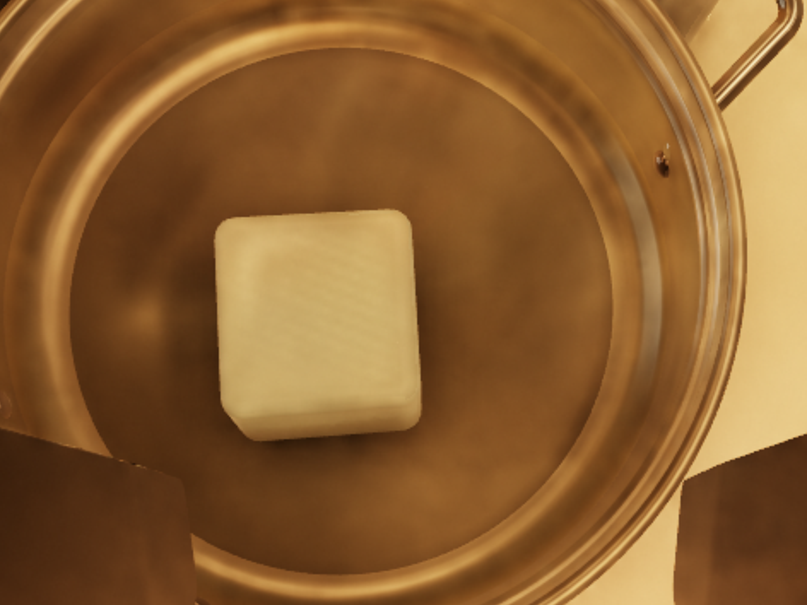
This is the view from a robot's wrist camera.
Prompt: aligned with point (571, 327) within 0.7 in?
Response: no

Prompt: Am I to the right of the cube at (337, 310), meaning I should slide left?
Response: yes

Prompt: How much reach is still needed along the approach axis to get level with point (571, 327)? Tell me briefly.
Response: Point (571, 327): 3 in.

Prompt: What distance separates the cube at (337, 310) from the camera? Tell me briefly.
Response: Depth: 7 in.

